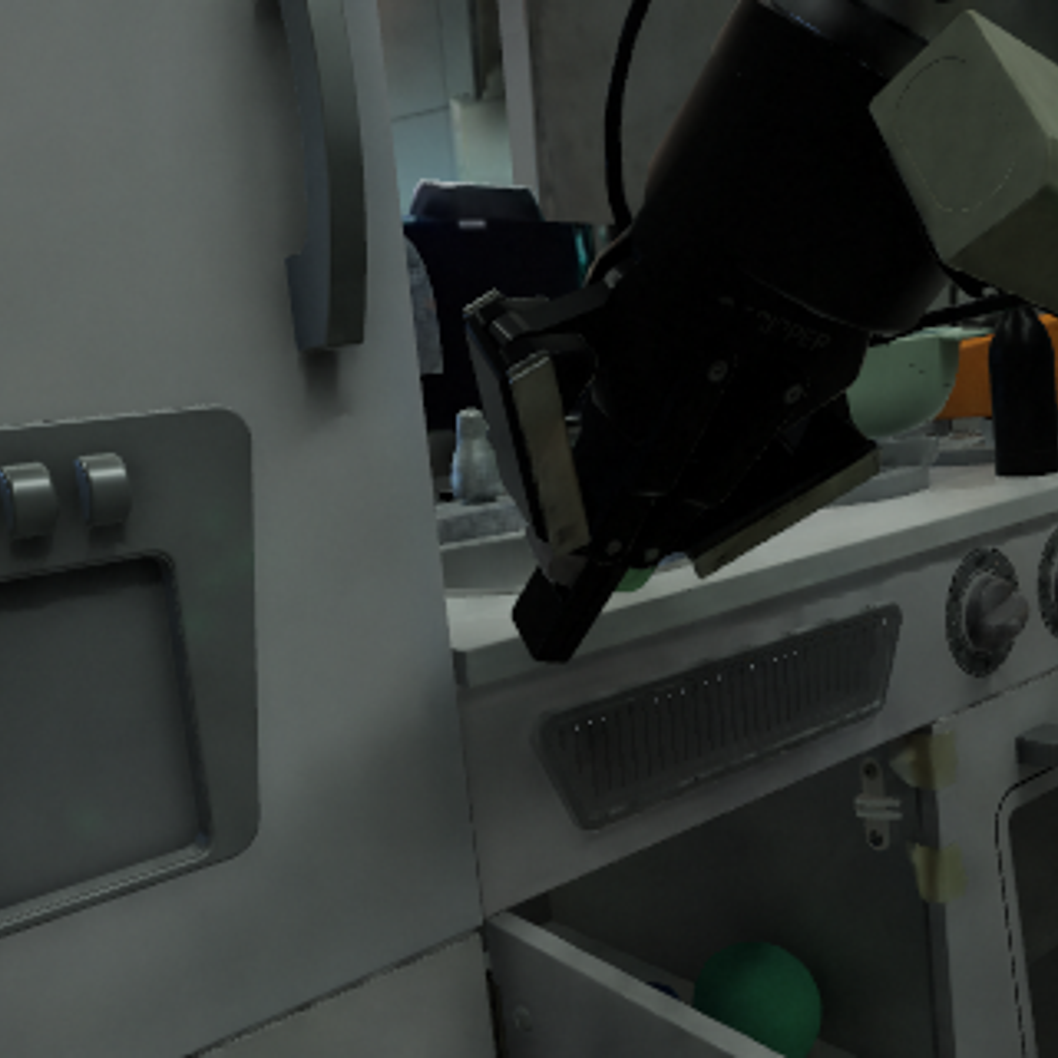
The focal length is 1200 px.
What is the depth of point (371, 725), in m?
0.35
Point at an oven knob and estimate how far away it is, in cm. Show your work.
Location: (990, 600)
Opposite edges: (996, 579), (996, 651)
Apparent size = 651 - 579 = 72 px
True size ≈ 3.2 cm
Depth = focal length * true size / apparent size = 1200 * 3.2 / 72 = 53.3 cm
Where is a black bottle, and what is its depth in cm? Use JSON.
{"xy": [1023, 352], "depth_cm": 60.0}
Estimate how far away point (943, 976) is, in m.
0.54
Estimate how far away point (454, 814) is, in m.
0.37
